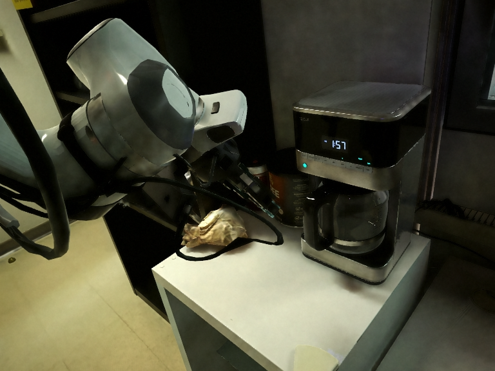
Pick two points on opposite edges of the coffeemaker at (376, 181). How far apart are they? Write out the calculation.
Actual size ≈ 23.8 cm
Edge pixels: (303, 172), (417, 187)
Apparent size = √((417 − 303)² + (187 − 172)²) = 115 px
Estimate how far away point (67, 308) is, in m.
1.933
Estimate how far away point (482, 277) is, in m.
0.859
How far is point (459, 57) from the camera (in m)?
0.734
